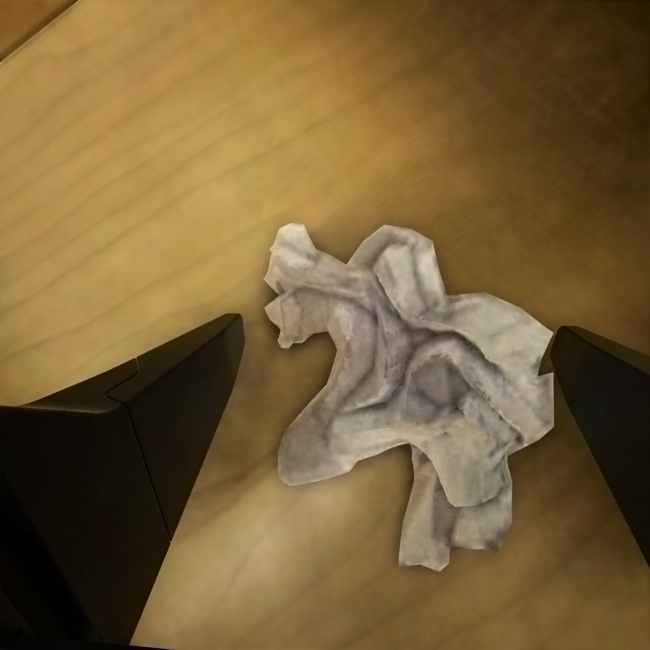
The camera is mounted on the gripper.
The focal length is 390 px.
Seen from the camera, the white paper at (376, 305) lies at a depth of 11 cm.
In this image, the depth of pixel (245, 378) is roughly 14 cm.
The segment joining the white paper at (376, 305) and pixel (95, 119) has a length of 15 cm.
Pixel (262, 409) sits 14 cm from the camera.
